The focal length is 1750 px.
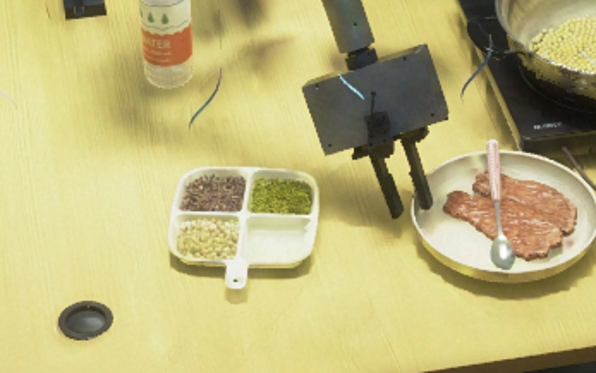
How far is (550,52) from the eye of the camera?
215.7 centimetres

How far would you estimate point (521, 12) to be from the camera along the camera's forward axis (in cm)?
218.1

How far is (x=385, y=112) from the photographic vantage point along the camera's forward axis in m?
1.93

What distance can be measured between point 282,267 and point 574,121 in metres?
0.40

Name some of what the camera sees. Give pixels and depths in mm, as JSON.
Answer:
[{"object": "white divided dish", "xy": [267, 231], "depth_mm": 1989}, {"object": "red brown meat slice", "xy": [526, 244], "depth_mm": 1944}, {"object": "off-white round plate", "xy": [466, 250], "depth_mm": 1953}]

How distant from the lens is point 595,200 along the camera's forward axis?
6.478ft

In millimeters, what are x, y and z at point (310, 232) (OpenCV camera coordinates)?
(14, 52, 1965)

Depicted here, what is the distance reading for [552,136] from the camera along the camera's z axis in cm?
203.8

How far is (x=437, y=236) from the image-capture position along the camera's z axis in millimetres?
1971

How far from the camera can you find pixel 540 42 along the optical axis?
218.0cm

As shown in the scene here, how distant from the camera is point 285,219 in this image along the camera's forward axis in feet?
6.50

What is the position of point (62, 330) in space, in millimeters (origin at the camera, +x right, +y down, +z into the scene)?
(-252, 155, 1870)
